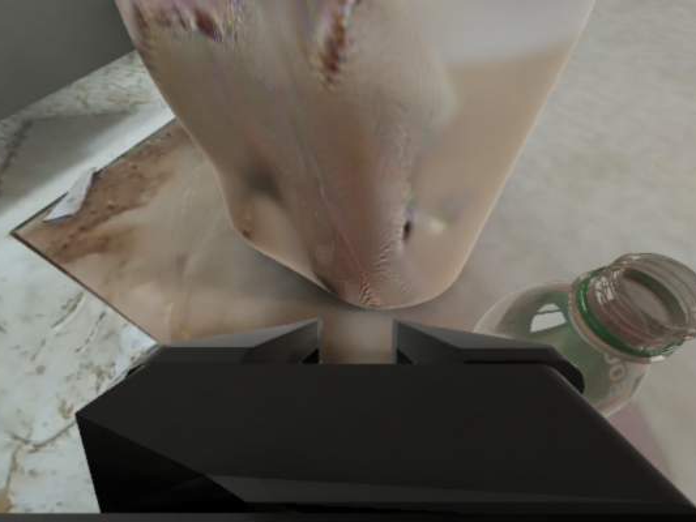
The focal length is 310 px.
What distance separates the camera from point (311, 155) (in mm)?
163

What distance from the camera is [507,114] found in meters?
0.136

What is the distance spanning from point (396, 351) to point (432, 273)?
144mm

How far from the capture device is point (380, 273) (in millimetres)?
236

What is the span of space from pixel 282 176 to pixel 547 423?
7.40 inches

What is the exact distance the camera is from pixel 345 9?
0.101 meters

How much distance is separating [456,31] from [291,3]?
2.28 inches

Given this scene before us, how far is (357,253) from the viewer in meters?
0.222

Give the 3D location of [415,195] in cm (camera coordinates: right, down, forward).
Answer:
(3.6, -3.4, 16.0)

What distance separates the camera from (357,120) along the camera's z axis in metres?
0.128

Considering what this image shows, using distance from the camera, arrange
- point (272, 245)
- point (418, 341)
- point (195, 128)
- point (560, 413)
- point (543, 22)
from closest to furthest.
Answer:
point (560, 413) → point (418, 341) → point (543, 22) → point (195, 128) → point (272, 245)

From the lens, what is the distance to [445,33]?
101 millimetres

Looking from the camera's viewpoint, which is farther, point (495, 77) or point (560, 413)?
point (495, 77)

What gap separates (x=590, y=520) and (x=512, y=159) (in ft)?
0.623

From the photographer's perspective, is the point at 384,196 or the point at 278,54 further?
the point at 384,196

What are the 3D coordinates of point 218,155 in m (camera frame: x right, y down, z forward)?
(-0.088, -0.072, 0.217)

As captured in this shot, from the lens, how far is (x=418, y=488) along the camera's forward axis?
0.102 feet
